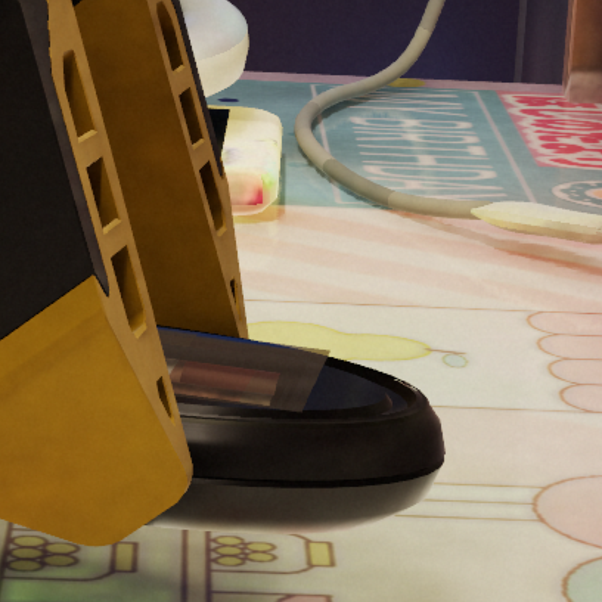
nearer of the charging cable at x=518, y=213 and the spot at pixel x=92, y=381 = spot at pixel x=92, y=381
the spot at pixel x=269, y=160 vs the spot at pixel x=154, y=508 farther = spot at pixel x=269, y=160
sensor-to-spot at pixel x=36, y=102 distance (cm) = 29.6
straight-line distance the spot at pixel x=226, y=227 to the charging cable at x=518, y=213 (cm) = 19.9
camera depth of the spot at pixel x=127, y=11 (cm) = 37.0
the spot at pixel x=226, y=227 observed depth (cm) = 38.8
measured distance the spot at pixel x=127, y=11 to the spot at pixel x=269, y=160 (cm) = 24.1
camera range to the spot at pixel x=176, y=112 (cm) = 37.2
